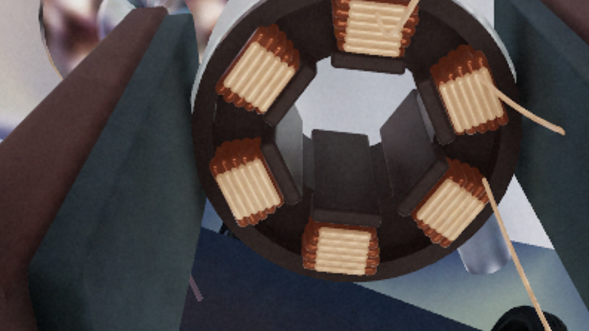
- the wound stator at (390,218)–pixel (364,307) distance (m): 0.78
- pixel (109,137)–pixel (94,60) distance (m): 0.02
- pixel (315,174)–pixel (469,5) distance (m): 0.03
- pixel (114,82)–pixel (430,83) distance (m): 0.03
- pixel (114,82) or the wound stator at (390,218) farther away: wound stator at (390,218)
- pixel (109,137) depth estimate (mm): 69
